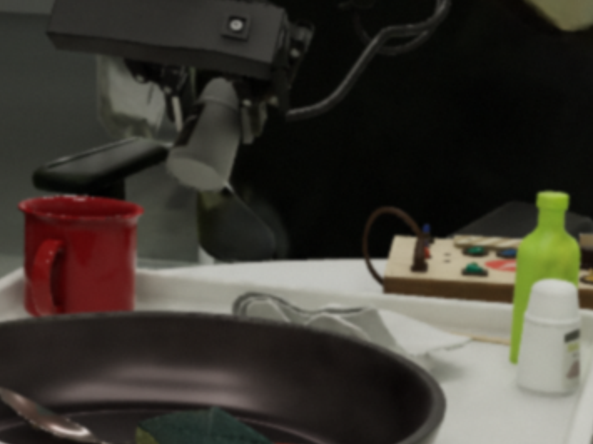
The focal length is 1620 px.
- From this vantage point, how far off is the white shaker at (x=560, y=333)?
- Approx. 1.03 m
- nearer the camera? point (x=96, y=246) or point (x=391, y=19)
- Point (x=96, y=246)
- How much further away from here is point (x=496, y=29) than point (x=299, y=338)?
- Approx. 1.03 m
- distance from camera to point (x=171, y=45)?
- Approx. 0.90 m
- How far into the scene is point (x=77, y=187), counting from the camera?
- Approx. 2.02 m
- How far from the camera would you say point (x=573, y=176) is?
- Approx. 2.04 m
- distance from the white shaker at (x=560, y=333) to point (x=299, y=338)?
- Approx. 0.18 m
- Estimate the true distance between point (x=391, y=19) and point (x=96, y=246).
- Approx. 0.94 m
